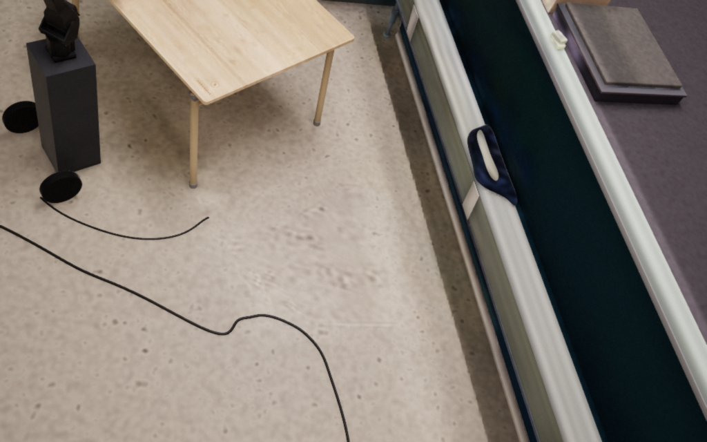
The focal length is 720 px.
Based on this photo, what's the distance between the flat rectangular slab seen at (602, 43) and the point at (486, 188), in meters? The flat rectangular slab seen at (602, 43) and the point at (486, 188) sit about 0.52 m from each other.
At what distance from the camera does the flat rectangular slab seen at (602, 43) appear, in meters? From the lens, the flat rectangular slab seen at (602, 43) is about 1.94 m away.
Tell me how far into the scene the point at (54, 27) sits, measured from the camera. Report lengths in meters. From the lens, the point at (54, 27) is about 1.99 m away.
Along the viewing direction, how far away is the point at (266, 341), in meters? The distance between the camera and the point at (266, 341) comes out to 2.18 m.
The point at (657, 309) is how far from the camera, in meters? The scene depth at the point at (657, 309) is 1.55 m.
